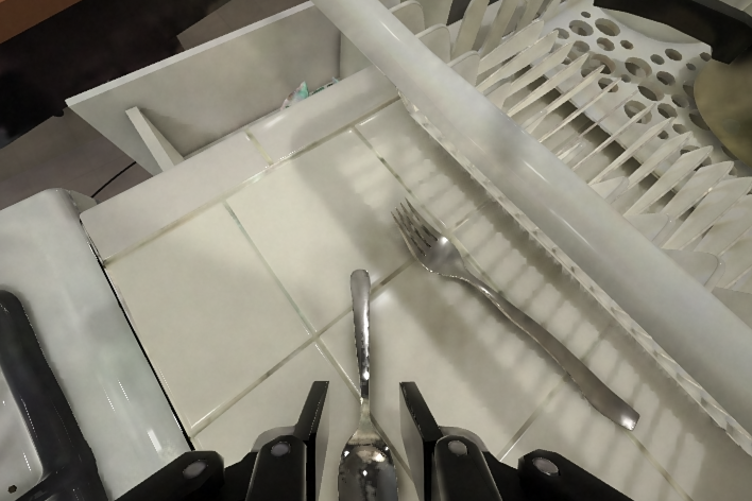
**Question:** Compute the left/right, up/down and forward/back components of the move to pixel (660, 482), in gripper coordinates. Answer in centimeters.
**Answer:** 16.4 cm right, 6.2 cm down and 4.2 cm forward

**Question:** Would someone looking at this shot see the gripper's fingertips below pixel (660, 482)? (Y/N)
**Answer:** N

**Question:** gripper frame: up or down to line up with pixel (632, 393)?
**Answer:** down

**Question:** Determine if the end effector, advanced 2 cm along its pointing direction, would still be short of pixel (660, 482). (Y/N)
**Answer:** Y

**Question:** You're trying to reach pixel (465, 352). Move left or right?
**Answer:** right

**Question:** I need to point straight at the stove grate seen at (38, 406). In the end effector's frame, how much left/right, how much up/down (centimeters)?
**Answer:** 16.6 cm left and 1.5 cm down

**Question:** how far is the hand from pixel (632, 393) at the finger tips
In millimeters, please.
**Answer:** 172 mm

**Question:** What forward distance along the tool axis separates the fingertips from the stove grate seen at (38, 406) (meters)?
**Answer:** 0.028 m

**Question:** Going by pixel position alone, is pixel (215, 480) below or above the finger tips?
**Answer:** below

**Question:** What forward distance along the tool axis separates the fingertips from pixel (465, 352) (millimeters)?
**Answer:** 51 mm

